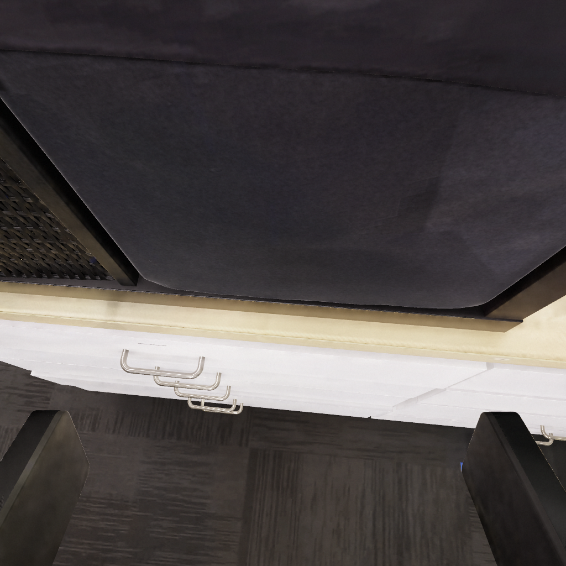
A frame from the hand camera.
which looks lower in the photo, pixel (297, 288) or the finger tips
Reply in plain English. The finger tips are lower in the photo.
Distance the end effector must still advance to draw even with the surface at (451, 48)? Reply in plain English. The approach depth from the fingertips to the surface at (451, 48) is about 0.097 m.
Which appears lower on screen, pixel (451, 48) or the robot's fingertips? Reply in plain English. The robot's fingertips are lower in the photo.
